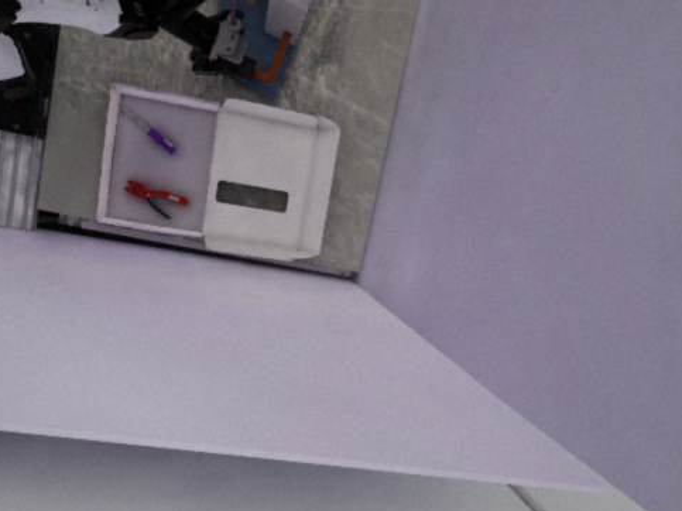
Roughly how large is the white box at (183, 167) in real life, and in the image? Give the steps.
Actual span ≈ 47.6 cm
Edge pixels: (103, 154), (330, 192)
Span in pixels = √((330 - 103)² + (192 - 154)²) = 230 px
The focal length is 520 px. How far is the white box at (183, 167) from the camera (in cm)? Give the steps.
Depth = focal length · actual span / span in pixels = 520 · 47.6 / 230 = 107.6 cm
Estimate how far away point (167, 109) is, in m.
1.096
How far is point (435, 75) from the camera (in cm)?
92.9
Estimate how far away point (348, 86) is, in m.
1.139
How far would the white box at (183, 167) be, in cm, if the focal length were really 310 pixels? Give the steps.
Depth = focal length · actual span / span in pixels = 310 · 47.6 / 230 = 64.2 cm
